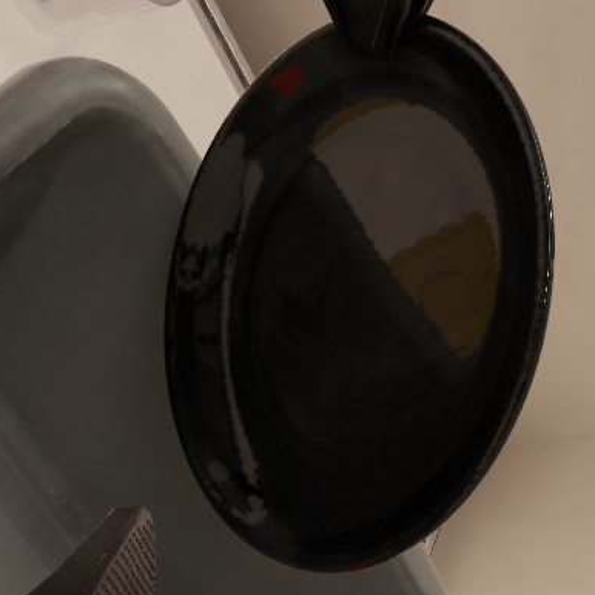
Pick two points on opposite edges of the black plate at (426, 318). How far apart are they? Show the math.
Physical size ≈ 15.0 cm
Edges: (303, 570), (415, 12)
Apparent size = √((415 - 303)² + (570 - 12)²) = 569 px
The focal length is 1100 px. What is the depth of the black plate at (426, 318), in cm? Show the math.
Depth = focal length · physical size / apparent size = 1100 · 15.0 / 569 = 29.0 cm
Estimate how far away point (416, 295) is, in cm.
29.4
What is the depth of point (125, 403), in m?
0.463
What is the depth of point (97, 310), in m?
0.439
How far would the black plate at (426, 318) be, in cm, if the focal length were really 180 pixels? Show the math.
Depth = focal length · physical size / apparent size = 180 · 15.0 / 569 = 4.7 cm
